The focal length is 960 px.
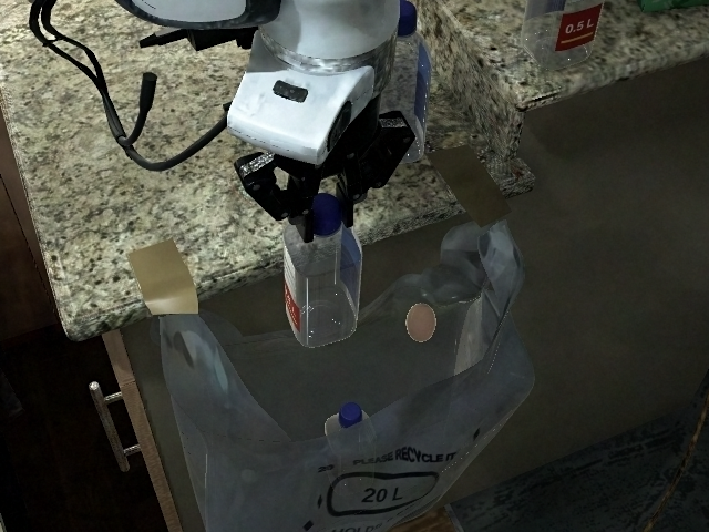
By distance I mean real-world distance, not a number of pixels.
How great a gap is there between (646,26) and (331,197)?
437mm

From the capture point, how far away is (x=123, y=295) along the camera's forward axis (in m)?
0.912

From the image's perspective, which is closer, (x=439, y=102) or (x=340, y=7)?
(x=340, y=7)

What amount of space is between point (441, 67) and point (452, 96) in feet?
0.127

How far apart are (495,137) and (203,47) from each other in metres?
0.450

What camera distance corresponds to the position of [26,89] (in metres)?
1.094

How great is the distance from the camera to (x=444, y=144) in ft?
3.428

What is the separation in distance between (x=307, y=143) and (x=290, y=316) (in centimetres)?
34.1

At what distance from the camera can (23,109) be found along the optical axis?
1073 millimetres

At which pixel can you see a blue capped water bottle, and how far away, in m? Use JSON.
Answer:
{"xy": [319, 305], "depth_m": 0.831}

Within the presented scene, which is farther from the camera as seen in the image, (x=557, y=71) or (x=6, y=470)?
(x=6, y=470)

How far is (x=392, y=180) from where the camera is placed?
3.315 ft

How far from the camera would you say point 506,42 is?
3.196 ft

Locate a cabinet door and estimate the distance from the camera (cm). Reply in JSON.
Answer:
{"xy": [149, 443], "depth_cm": 114.8}

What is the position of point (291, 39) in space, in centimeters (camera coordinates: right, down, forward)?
(-3.7, -13.4, 56.4)

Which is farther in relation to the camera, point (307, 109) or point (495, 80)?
point (495, 80)

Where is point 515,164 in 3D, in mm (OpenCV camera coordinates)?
(173, -109, 1027)

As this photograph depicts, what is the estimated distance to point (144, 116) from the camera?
0.669 metres

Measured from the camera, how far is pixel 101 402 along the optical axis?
1.116 m
